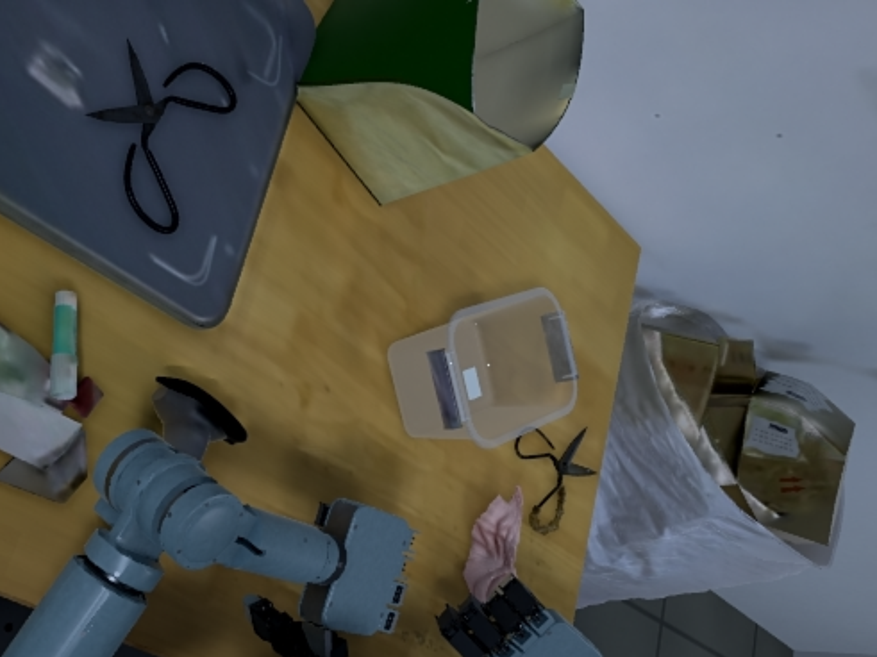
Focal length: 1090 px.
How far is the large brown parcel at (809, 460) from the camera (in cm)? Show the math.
Physical size ~ 16.2 cm
Opposite edges: (743, 446), (846, 468)
Size in the image = sqrt((846 - 743)**2 + (468 - 446)**2) = 105 px
Depth = focal length * physical size / size in the image = 1090 * 16.2 / 105 = 168.2 cm
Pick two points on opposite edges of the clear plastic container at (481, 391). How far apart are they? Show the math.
Physical size ~ 16.9 cm
Opposite edges: (466, 307), (505, 442)
Size in the image = sqrt((505 - 466)**2 + (442 - 307)**2) = 141 px
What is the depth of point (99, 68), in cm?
105.6
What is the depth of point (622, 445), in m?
1.85
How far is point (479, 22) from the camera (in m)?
1.33
